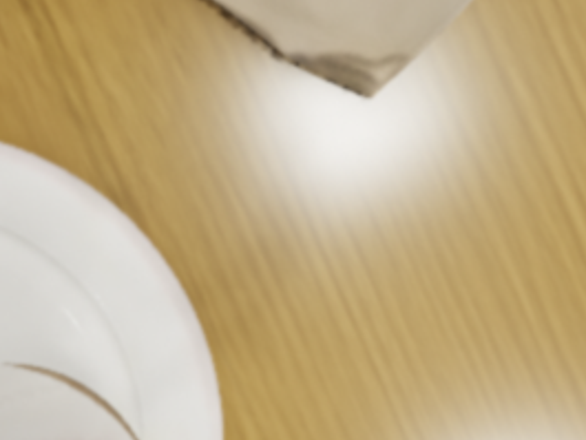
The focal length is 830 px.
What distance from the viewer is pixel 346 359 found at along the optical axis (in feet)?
0.841

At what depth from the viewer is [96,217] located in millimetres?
246

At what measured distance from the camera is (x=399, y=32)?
0.261 m

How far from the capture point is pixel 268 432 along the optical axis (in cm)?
25.2

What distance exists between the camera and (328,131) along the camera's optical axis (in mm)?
259

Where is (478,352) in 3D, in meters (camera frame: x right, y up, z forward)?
(0.055, -0.041, 0.262)

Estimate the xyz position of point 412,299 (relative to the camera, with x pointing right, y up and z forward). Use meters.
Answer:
(0.035, -0.024, 0.260)

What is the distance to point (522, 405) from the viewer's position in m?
0.263

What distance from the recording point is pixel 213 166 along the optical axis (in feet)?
0.834

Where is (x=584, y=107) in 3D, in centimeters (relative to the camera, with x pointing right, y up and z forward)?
(8.5, 3.3, 27.0)

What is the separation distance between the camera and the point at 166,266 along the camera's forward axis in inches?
9.79

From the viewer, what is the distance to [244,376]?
25.2 cm
